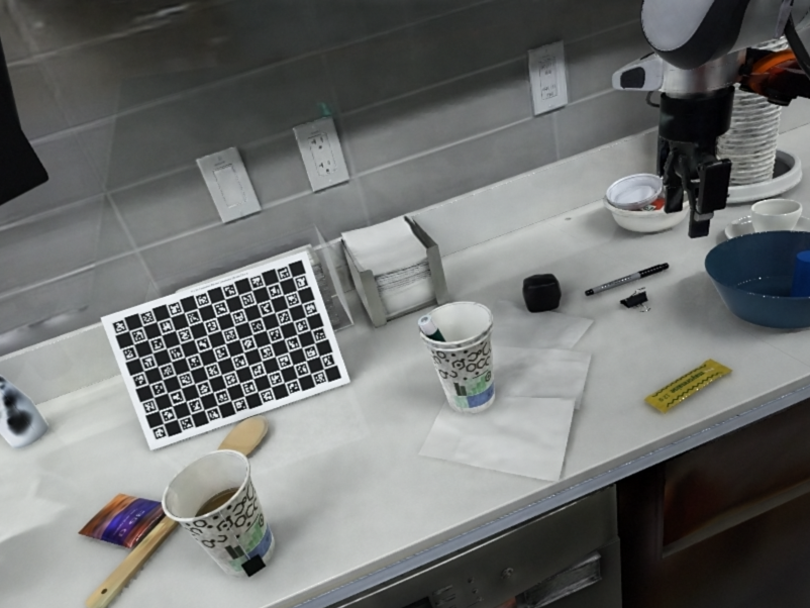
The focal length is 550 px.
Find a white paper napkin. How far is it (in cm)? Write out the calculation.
Position in the image: (518, 424)
Edges: (437, 415), (567, 440)
Size in pixels = sqrt((567 - 437)**2 + (440 - 415)**2) = 132 px
True size ~ 16.5 cm
Depth = focal length * true size / size in pixels = 550 * 16.5 / 132 = 68.8 cm
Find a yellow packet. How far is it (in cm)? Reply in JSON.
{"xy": [683, 387], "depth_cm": 63.7}
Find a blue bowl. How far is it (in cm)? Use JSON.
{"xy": [765, 285], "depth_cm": 76.0}
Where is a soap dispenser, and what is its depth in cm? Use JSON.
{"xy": [11, 406], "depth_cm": 86.4}
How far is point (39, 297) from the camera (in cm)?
93.9
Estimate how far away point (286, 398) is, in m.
0.810
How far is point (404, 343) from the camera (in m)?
0.872
